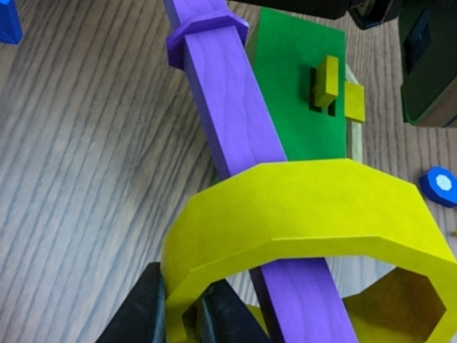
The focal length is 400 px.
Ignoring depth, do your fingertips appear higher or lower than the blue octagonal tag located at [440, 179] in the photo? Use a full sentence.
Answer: In the photo, the fingertips appear lower than the blue octagonal tag located at [440, 179].
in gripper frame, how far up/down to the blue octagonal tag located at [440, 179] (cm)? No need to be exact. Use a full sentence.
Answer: In the tool frame, the vertical correction needed to align with the blue octagonal tag located at [440, 179] is 8 cm down.
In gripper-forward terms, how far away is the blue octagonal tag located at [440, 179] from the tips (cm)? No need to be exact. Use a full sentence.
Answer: The remaining forward travel before the fingers are even with the blue octagonal tag located at [440, 179] is 19 cm.
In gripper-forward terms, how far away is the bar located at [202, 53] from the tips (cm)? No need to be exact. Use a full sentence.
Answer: The remaining forward travel before the fingers are even with the bar located at [202, 53] is 3 cm.
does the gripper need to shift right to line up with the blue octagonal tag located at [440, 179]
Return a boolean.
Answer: True
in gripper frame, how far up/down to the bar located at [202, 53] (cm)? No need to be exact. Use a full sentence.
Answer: For the arm to point straight at the bar located at [202, 53], its up/down shift in the gripper's own frame is 5 cm up.
